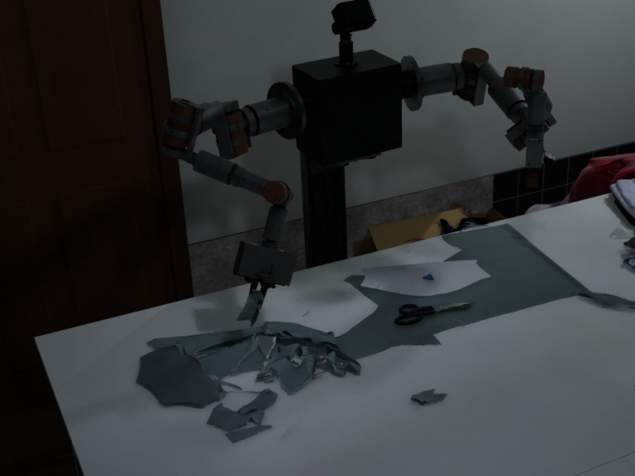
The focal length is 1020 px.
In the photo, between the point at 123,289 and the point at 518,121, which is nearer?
the point at 518,121

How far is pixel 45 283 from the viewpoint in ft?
12.269

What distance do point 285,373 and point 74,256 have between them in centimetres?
148.0

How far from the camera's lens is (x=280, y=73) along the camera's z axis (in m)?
3.817

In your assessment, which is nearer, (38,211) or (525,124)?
(525,124)

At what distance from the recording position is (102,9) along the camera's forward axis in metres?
3.412

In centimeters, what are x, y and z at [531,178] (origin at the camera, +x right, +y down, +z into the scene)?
(58.6, -16.4, 279.2)

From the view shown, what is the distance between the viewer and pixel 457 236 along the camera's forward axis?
3155 mm

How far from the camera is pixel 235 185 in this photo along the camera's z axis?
8.394 feet

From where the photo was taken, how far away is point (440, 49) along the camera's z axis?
4.060m

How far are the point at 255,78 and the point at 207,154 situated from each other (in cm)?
127.2

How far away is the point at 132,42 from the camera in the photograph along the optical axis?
3.509 m

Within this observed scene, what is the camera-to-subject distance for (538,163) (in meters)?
2.731

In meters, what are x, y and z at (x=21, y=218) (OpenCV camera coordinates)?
(-1.046, -0.069, 3.593)

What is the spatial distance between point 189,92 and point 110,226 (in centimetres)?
57.2

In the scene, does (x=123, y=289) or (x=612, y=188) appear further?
(x=123, y=289)

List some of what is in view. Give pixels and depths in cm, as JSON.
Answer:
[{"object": "grey fabric strip", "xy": [250, 309], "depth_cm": 255.3}, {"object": "grey fabric sheet", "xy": [490, 245], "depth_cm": 309.2}, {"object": "black handled scissors", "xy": [438, 308], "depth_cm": 276.3}]

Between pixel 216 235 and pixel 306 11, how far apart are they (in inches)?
36.41
